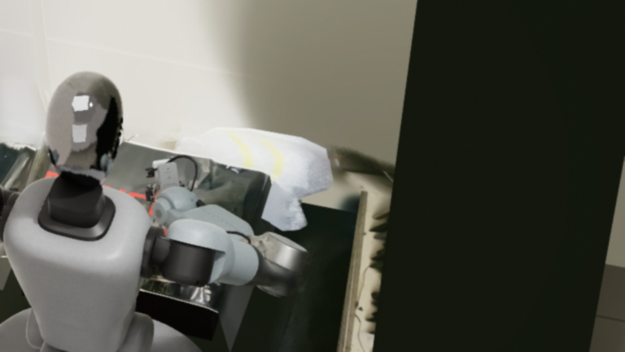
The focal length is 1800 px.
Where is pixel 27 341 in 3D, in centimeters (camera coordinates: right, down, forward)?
(-62.1, 36.0, 392.4)

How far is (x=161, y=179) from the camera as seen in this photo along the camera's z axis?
4.049m

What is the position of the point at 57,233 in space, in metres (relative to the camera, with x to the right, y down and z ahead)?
(-0.477, 0.107, 3.375)

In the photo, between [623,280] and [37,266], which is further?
[623,280]

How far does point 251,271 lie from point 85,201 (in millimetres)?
412

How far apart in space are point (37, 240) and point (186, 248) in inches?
11.01

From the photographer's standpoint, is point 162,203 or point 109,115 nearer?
point 109,115

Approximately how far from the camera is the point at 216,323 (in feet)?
14.025

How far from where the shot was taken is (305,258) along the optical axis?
375.3cm

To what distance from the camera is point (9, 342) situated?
392.3 cm

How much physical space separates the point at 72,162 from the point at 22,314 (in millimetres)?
824

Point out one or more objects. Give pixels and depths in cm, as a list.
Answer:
- white crumpled packaging [290,156]: 436.0 cm

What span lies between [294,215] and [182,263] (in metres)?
0.973

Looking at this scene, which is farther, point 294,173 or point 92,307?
point 294,173

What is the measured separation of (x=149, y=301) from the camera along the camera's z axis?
418.4 centimetres

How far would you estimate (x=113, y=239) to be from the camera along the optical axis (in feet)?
11.082

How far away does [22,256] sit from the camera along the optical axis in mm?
3383

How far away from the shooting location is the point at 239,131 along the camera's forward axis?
14.185ft
